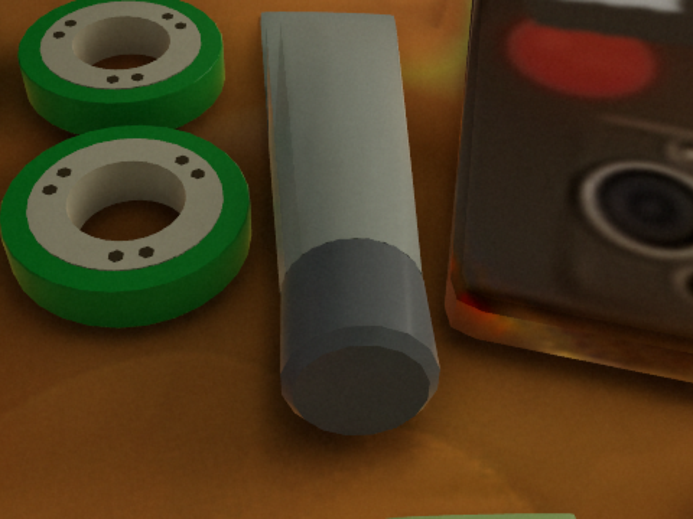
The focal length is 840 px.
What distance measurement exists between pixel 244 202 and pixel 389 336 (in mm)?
59

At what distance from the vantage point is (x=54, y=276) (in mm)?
165

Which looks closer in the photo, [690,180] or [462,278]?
[462,278]

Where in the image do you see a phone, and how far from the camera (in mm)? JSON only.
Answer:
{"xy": [638, 202], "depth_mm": 188}

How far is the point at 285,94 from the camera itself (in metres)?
0.210

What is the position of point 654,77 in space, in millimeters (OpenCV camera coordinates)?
(81, -48, 223)

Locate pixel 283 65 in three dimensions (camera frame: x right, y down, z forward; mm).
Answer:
(-17, -52, 224)

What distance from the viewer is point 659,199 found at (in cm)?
18.9

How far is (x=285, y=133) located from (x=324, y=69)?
1.29 inches

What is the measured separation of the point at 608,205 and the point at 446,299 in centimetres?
4.4

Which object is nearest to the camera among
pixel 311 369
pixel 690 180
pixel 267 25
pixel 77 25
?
pixel 311 369

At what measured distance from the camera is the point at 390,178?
0.177 m

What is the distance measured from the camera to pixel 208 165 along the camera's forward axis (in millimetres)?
190

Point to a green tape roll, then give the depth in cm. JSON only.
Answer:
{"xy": [68, 263], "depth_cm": 16.8}

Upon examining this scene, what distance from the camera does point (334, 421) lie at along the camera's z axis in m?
0.149

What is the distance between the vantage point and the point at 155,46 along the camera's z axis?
235mm

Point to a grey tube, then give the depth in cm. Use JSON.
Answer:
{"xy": [324, 97], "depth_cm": 20.4}

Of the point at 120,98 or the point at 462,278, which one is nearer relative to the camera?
the point at 462,278

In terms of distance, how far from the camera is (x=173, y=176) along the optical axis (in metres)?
0.188
